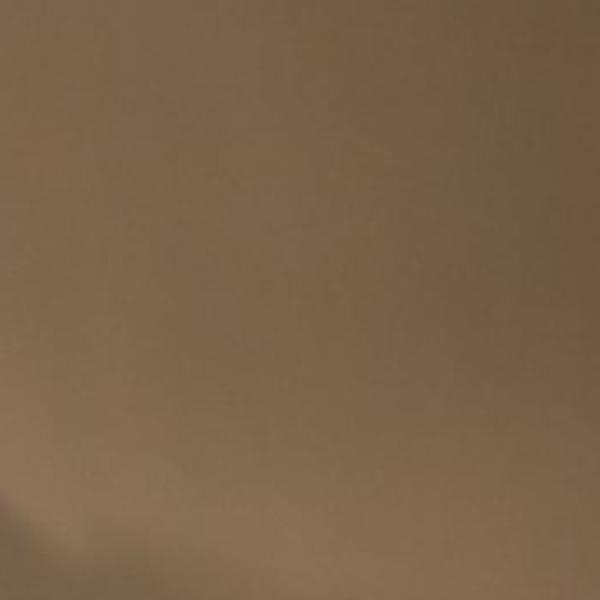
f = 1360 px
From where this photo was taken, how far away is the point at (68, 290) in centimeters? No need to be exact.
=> Approximately 6 centimeters
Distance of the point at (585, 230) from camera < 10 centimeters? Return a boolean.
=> True
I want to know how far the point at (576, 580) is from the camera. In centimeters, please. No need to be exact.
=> Approximately 6 centimeters
